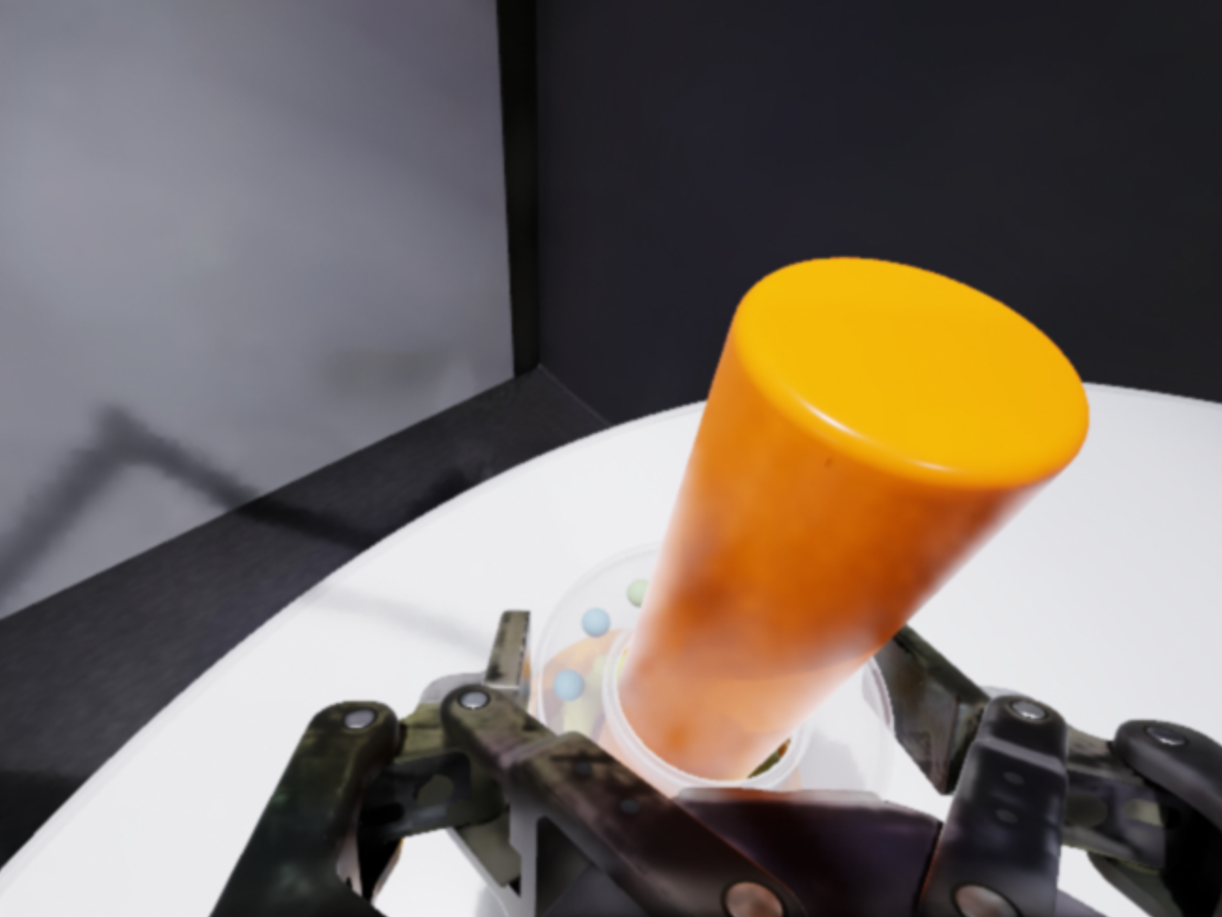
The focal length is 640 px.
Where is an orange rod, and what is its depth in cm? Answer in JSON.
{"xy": [840, 539], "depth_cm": 7.2}
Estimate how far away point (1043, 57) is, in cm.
76.0
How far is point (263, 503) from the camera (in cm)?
168.8
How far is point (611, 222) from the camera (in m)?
1.489
